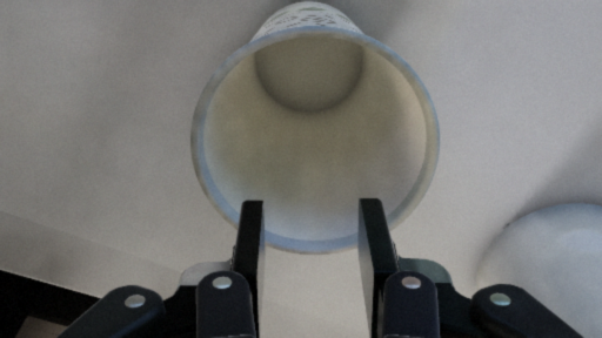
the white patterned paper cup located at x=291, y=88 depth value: 0.33 m
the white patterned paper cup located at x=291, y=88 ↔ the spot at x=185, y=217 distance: 0.10 m
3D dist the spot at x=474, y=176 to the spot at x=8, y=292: 0.88 m
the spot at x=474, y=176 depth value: 0.36 m
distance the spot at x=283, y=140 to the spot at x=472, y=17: 0.11 m
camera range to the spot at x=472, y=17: 0.32 m
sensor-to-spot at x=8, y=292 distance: 1.01 m
